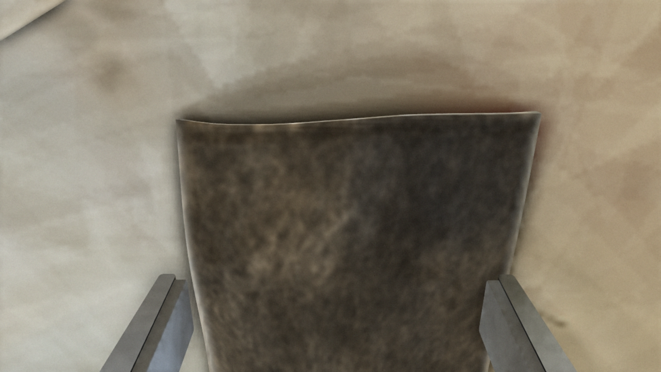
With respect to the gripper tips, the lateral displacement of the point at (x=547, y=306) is 3 inches right.
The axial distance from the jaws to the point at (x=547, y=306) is 1 inch.
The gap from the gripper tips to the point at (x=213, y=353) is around 2 inches.
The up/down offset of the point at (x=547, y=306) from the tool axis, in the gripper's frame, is 1 inch down.
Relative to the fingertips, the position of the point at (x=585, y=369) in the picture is lower.
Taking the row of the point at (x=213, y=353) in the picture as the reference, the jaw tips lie above it.
